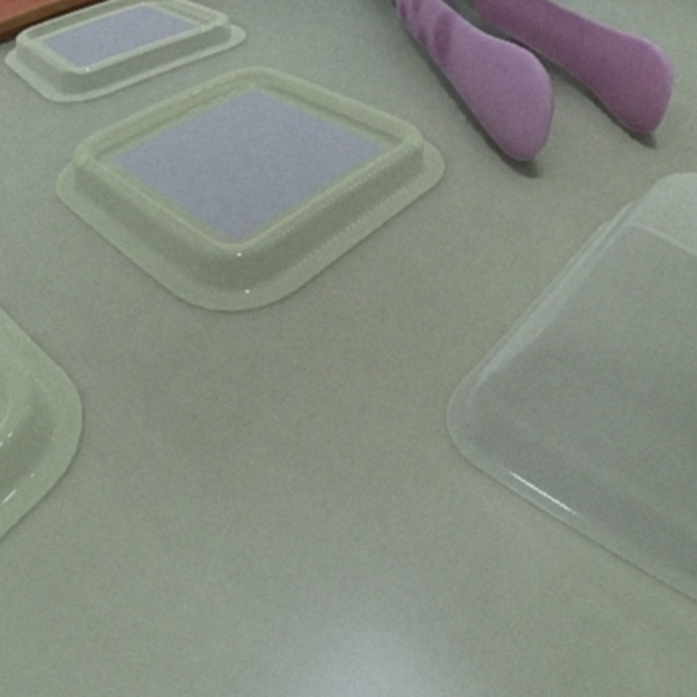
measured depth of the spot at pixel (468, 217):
11.6 centimeters
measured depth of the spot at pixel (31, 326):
9.5 centimeters
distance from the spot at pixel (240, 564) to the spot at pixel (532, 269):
7.2 centimeters
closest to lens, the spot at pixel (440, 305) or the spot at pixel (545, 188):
the spot at pixel (440, 305)
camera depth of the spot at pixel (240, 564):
7.1 centimeters
